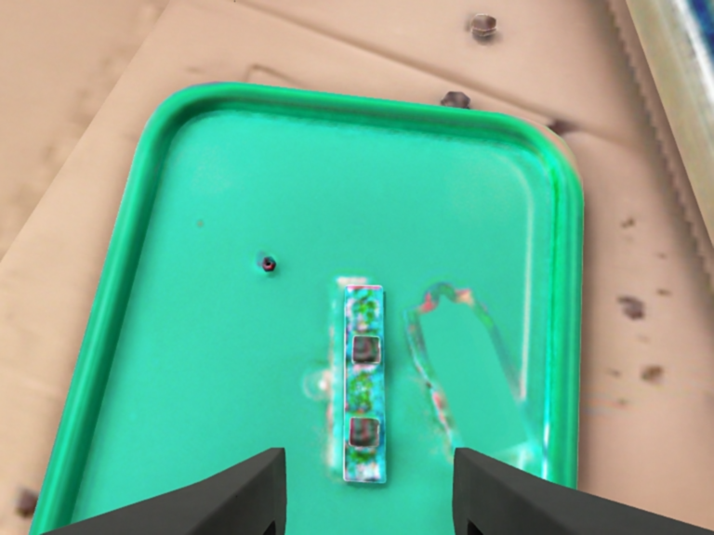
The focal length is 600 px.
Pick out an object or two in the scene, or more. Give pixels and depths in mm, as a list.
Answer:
- small narrow electronic strip [364, 450]: 167 mm

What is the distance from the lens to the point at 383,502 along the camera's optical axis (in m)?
0.165

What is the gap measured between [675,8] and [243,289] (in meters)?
0.159

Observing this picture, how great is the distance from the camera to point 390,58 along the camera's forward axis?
21.7 centimetres

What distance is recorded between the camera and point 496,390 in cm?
17.5

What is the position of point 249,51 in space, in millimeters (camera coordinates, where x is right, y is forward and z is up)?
(-39, 218, 79)

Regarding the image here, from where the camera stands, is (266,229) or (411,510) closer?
(411,510)

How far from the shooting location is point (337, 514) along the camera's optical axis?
0.540ft

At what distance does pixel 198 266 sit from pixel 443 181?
0.083 meters

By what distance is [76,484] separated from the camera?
0.166m

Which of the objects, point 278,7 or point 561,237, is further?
point 278,7

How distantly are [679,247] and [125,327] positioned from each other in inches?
6.98

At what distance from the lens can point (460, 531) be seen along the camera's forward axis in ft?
0.347

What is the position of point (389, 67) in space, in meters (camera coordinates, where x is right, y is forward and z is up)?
(0.012, 0.216, 0.073)

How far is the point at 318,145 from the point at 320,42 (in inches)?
1.84

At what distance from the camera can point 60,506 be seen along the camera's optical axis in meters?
0.161

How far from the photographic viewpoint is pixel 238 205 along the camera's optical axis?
19.3cm

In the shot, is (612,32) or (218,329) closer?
(218,329)
